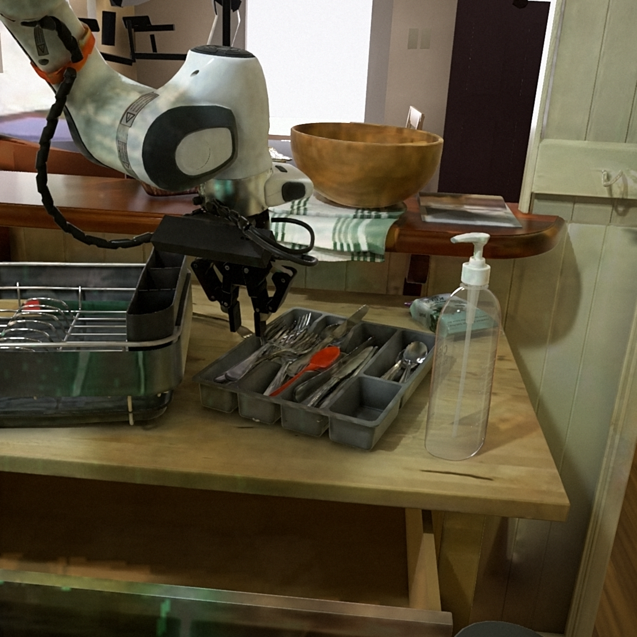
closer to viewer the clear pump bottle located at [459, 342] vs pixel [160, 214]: the clear pump bottle located at [459, 342]
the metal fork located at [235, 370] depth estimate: 98 cm
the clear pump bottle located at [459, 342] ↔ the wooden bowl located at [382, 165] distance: 50 cm
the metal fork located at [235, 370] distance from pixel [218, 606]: 33 cm
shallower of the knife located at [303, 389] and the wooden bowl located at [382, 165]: the knife
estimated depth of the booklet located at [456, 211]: 139 cm
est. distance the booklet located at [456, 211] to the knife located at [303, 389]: 58 cm
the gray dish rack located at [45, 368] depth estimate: 87 cm
